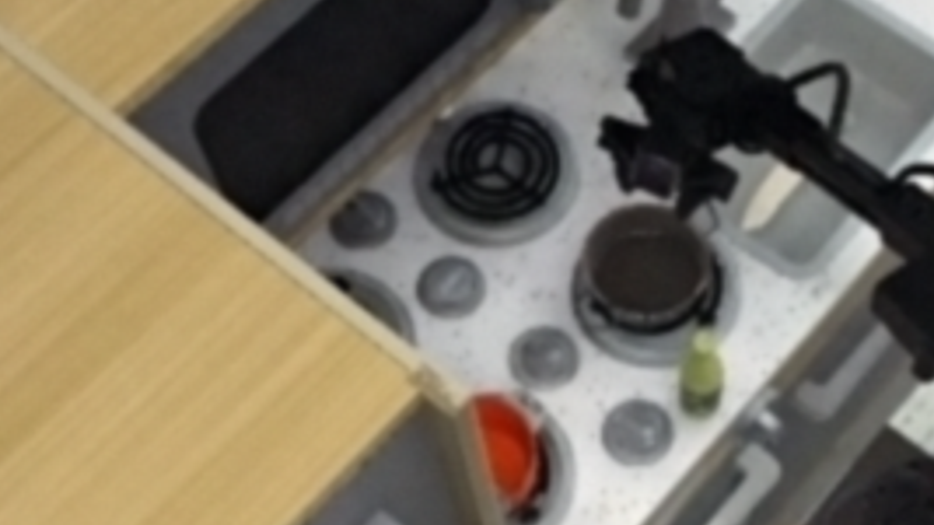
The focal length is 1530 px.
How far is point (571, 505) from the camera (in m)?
1.129
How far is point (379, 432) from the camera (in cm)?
66.5
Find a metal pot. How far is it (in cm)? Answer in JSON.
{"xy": [638, 243], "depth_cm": 119.8}
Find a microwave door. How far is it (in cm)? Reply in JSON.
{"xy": [302, 71], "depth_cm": 85.6}
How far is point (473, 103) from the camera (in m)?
1.275
